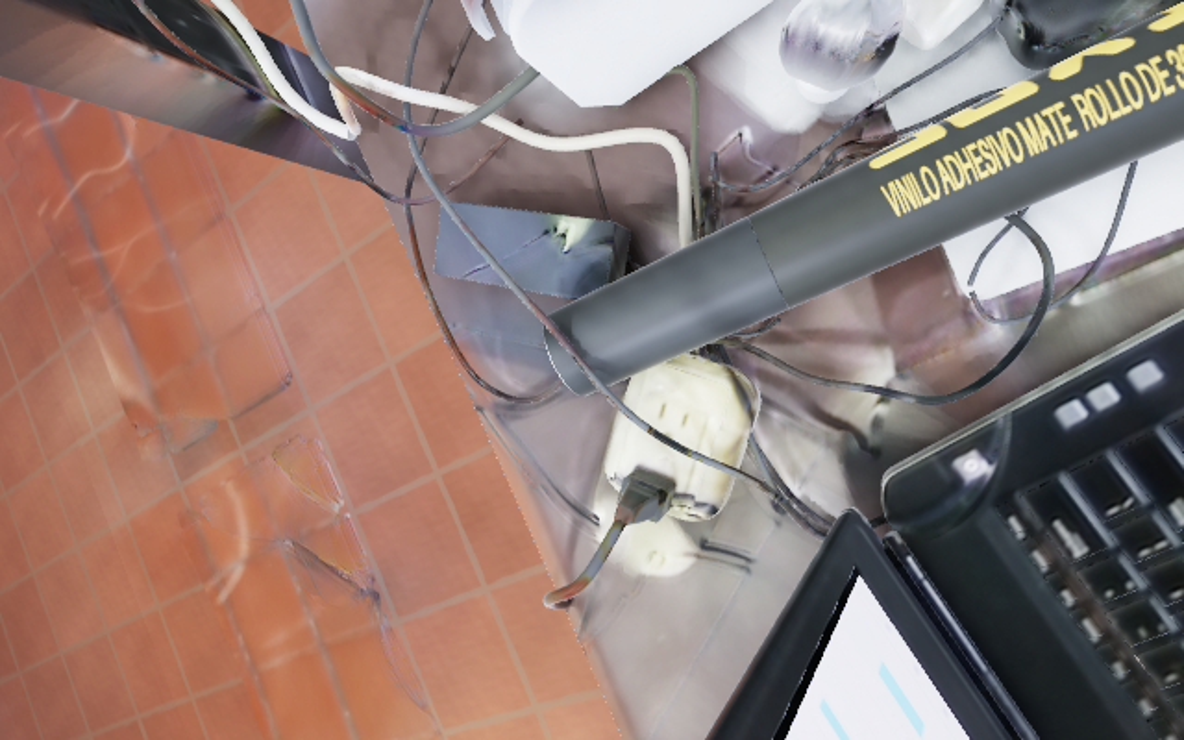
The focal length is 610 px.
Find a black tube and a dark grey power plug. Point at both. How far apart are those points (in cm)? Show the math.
Black tube: at (938, 171), depth ≈ 24.7 cm
Dark grey power plug: at (642, 500), depth ≈ 29.8 cm
Offset across the image ≈ 18.5 cm
Depth offset = 29.8 - 24.7 = 5.1 cm
Distance = √(offset across the image² + depth offset²) = √(18.5² + 5.1²) = 19.2 cm
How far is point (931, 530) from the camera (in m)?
0.28
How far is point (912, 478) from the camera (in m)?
0.28
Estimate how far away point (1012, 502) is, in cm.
27.0
